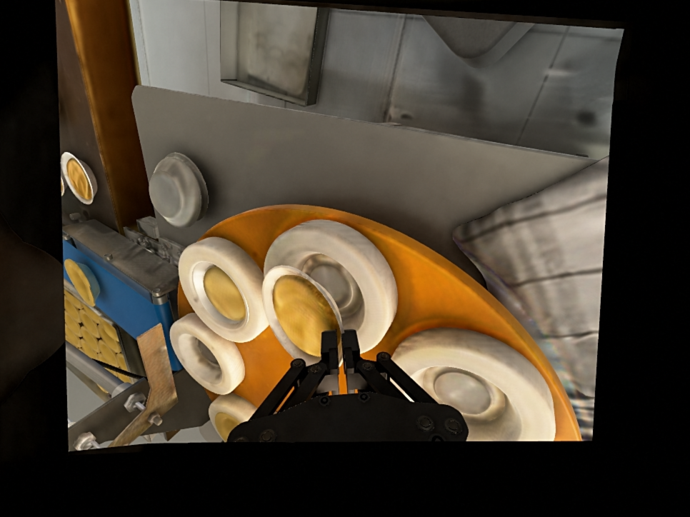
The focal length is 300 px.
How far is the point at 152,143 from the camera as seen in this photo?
0.352m

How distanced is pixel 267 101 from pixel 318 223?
1.185m

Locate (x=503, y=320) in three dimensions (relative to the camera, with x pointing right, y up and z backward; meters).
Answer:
(0.093, -0.036, -0.177)

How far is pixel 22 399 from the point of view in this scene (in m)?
0.012

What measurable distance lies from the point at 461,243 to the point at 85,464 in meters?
0.225

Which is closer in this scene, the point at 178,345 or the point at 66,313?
the point at 178,345

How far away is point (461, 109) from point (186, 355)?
0.933 meters

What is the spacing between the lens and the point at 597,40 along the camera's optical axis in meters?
0.713

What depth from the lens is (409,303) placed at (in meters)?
0.202

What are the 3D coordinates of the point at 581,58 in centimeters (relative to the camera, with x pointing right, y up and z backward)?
(56.8, 48.3, -73.6)

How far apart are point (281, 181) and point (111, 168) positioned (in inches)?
12.35

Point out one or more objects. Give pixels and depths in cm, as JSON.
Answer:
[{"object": "pastry shell", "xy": [82, 285], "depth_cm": 45.6}, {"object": "filled tart mold", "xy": [73, 169], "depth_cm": 43.3}, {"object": "bent metal strip", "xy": [149, 349], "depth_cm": 31.5}]

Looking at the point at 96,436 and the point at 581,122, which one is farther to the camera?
the point at 581,122

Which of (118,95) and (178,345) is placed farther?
(118,95)

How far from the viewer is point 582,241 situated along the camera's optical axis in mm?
184

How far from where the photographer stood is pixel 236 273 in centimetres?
24.7

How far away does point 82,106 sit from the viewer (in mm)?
386

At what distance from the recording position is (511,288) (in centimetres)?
21.3
